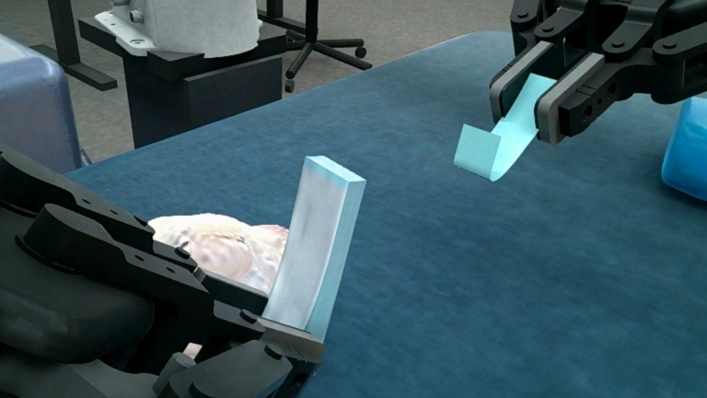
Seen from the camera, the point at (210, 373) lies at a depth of 4.5 inches.
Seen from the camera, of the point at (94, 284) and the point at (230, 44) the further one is the point at (230, 44).
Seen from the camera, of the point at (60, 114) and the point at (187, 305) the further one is the point at (60, 114).
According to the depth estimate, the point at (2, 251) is 4.4 inches from the camera.
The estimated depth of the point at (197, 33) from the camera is 27.4 inches.
